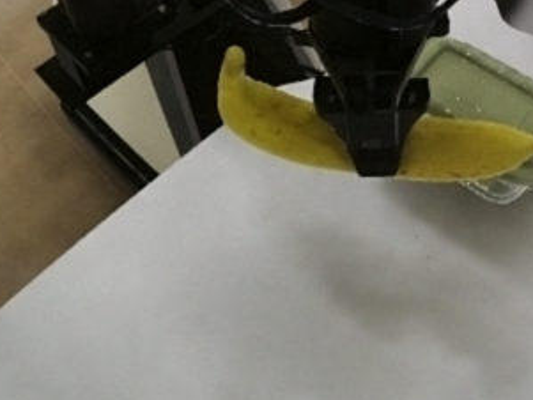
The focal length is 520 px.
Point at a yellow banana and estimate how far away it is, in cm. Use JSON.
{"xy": [255, 114], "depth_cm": 27.1}
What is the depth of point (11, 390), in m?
0.271
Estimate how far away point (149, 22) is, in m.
0.498
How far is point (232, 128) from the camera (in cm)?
27.8
